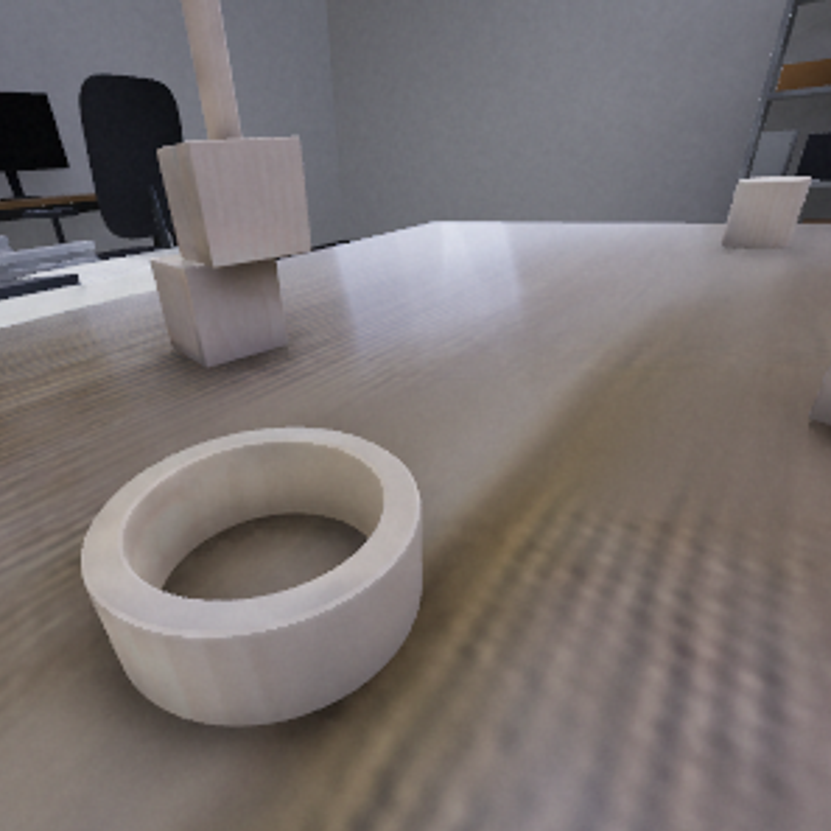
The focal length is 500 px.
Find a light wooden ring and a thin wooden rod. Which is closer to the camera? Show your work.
Light wooden ring: pixel (202, 656), depth ≈ 4.7 cm
Thin wooden rod: pixel (219, 82), depth ≈ 12.5 cm
Depths: 4.7 < 12.5
Closer: light wooden ring
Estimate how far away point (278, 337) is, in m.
0.16
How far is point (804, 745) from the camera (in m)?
0.05
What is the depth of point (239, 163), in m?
0.13
